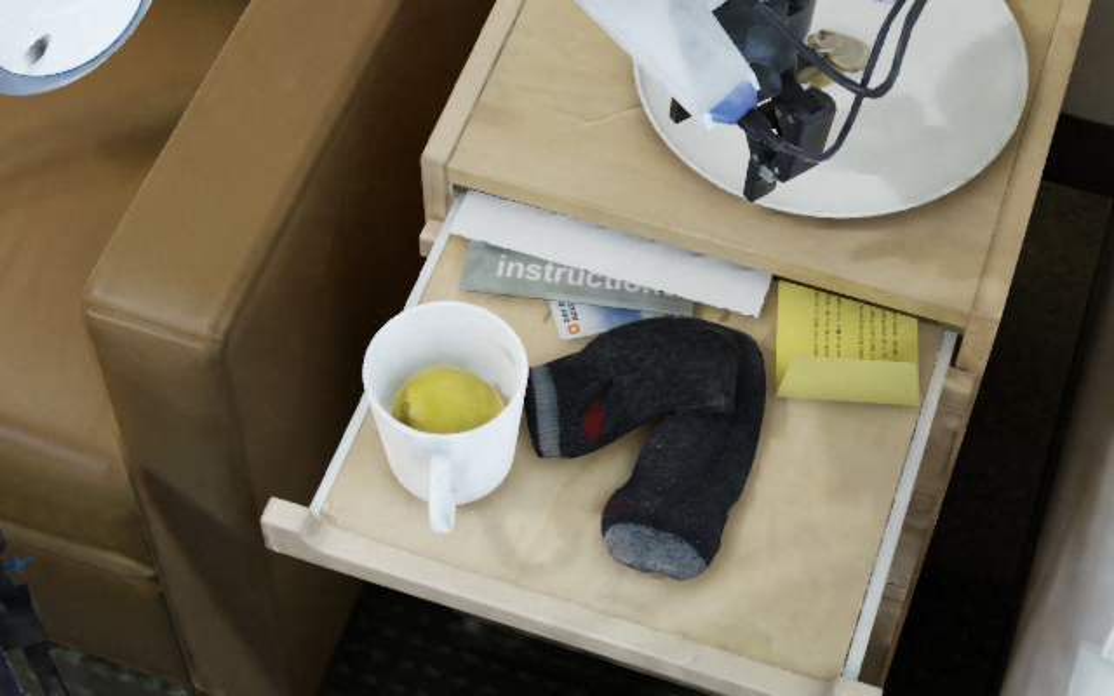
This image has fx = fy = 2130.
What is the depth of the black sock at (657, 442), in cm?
132.6
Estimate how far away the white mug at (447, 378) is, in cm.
131.0
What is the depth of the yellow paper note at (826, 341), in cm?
137.5
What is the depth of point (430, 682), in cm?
200.3
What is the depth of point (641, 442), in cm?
134.1
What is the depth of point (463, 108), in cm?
144.1
